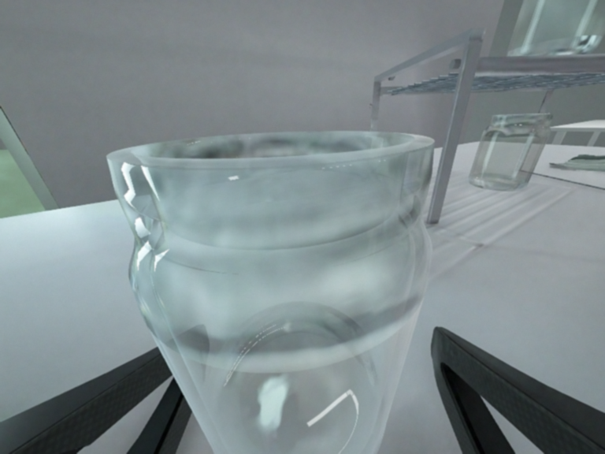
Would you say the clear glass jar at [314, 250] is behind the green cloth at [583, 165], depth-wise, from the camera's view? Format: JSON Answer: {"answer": false}
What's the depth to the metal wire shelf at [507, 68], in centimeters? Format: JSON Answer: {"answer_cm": 18.8}
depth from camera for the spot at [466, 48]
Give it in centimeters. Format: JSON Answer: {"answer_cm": 17.9}
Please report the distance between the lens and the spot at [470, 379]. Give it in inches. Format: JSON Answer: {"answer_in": 2.5}
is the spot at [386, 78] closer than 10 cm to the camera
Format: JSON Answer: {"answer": false}
